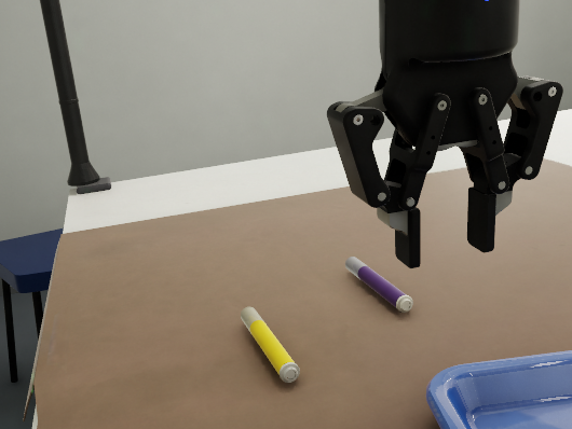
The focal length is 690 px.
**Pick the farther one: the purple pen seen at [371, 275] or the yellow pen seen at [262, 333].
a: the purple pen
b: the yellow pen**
a

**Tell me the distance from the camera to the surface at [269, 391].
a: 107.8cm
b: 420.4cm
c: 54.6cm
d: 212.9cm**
c

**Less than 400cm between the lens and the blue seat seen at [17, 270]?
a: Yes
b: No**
a

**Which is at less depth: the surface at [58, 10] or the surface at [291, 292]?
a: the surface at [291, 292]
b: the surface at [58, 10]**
a

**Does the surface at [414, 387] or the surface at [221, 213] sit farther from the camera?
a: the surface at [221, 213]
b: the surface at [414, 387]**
a

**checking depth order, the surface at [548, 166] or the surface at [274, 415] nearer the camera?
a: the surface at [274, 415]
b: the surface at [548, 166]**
a

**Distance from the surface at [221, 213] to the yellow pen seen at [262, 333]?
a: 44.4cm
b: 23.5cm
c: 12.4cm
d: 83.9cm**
a

